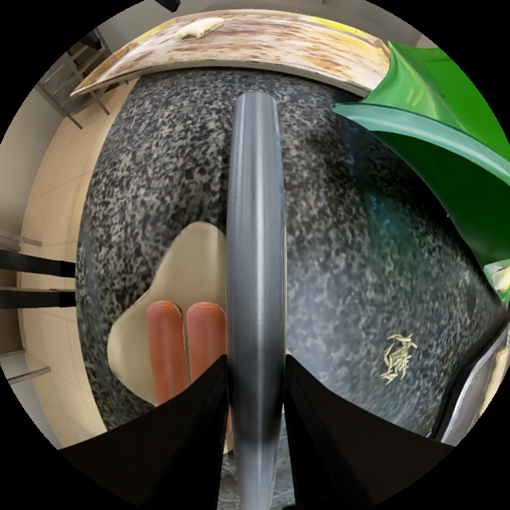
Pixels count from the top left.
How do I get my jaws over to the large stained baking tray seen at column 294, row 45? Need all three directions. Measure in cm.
Right: 6.4 cm, up: 36.3 cm, forward: 18.0 cm.
